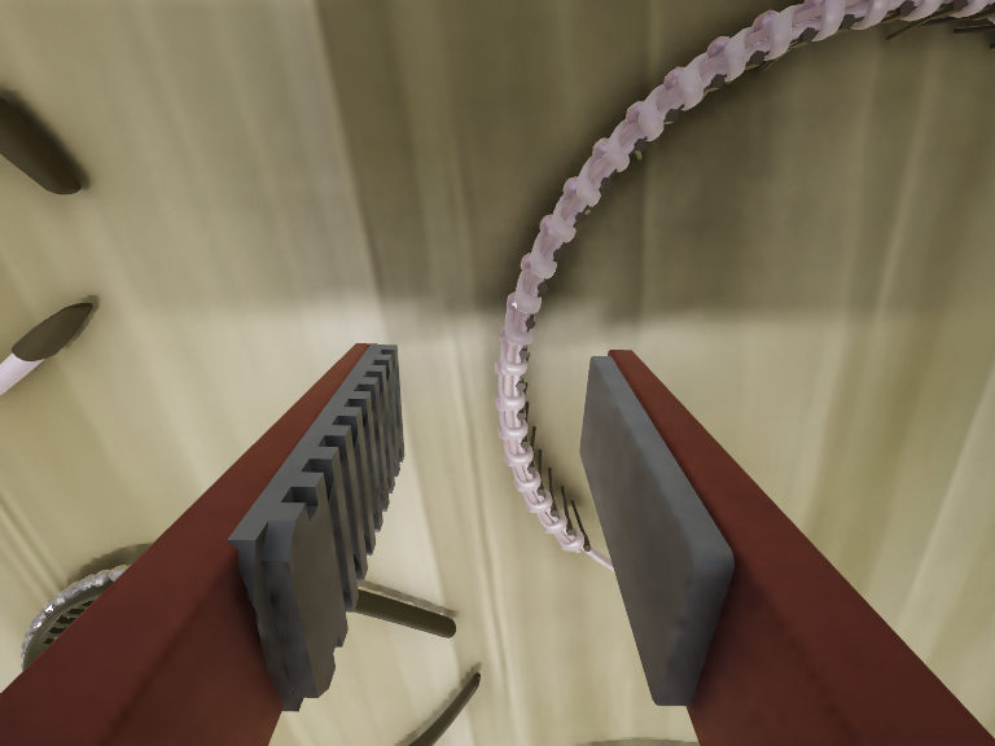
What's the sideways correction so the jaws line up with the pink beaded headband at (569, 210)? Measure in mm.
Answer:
13 millimeters right
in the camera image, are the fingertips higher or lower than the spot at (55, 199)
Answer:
lower
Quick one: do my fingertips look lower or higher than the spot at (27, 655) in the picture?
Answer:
higher
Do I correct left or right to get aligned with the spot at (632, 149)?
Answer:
right
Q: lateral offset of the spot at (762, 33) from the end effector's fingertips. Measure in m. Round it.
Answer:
0.04 meters right
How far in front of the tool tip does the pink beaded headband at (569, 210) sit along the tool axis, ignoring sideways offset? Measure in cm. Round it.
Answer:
2 centimeters
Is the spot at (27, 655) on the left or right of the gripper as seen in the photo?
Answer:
left
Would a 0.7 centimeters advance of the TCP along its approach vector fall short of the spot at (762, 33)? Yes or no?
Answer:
yes
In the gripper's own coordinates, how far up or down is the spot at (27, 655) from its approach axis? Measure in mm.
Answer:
95 millimeters down
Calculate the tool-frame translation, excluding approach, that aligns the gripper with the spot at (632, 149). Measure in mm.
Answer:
23 millimeters right and 38 millimeters up
